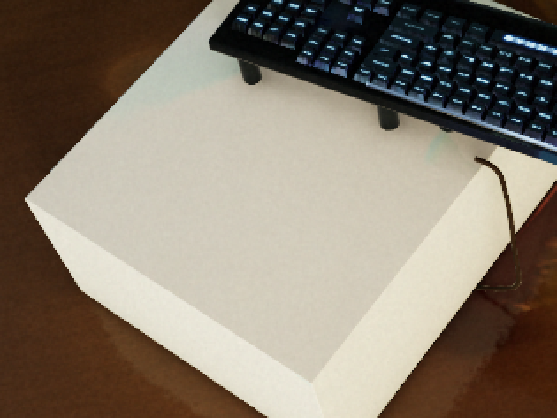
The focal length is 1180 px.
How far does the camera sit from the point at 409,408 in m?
1.07

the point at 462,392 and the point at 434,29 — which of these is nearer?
the point at 434,29

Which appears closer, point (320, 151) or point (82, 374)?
point (320, 151)

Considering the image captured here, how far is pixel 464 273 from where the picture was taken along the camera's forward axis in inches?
42.66

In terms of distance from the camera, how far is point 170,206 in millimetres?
1031

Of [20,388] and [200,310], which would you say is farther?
[20,388]

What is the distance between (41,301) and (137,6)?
15.98 inches

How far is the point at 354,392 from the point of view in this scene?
99.7 cm

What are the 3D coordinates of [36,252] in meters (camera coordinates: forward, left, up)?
(1.240, 0.256, -0.046)

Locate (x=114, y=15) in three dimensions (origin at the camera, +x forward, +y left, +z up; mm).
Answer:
(1414, 198, 233)

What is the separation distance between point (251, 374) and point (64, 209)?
0.22 meters

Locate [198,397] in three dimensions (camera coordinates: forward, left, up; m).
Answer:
(1.114, 0.075, -0.177)

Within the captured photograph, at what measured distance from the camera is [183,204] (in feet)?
3.38

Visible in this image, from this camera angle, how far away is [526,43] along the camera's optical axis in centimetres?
98.3

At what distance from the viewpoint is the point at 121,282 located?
41.94 inches

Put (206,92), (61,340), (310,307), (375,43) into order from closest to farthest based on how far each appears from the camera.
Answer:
(310,307) → (375,43) → (206,92) → (61,340)

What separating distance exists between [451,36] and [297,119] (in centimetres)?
15.5

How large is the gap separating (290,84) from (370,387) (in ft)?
0.92

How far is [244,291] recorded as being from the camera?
3.184ft

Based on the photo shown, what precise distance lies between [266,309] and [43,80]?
546 mm

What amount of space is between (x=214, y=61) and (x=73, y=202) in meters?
0.19

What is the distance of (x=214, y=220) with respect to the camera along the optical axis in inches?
39.95

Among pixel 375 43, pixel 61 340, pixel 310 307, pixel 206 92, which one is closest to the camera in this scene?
pixel 310 307
